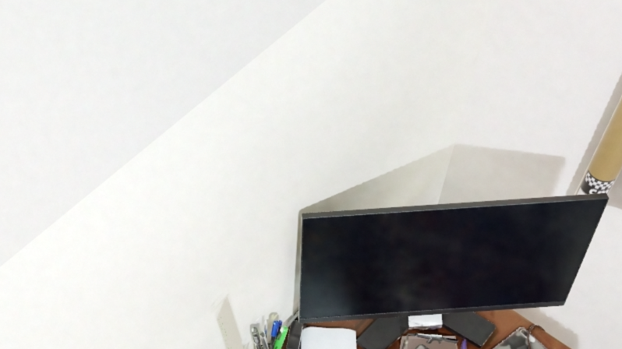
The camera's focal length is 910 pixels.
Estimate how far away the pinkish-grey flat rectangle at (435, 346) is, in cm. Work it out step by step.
True size ≈ 10.9 cm
Opposite edges: (399, 345), (457, 348)
Apparent size = √((457 − 399)² + (348 − 345)²) = 58 px
Depth = focal length × true size ÷ apparent size = 910 × 10.9 ÷ 58 = 171.0 cm
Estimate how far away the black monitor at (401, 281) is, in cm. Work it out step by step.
True size ≈ 49.6 cm
Opposite edges: (299, 288), (579, 269)
Apparent size = √((579 − 299)² + (288 − 269)²) = 281 px
Depth = focal length × true size ÷ apparent size = 910 × 49.6 ÷ 281 = 160.6 cm
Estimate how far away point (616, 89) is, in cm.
156.8
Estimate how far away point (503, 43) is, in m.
1.672
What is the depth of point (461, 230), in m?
1.502
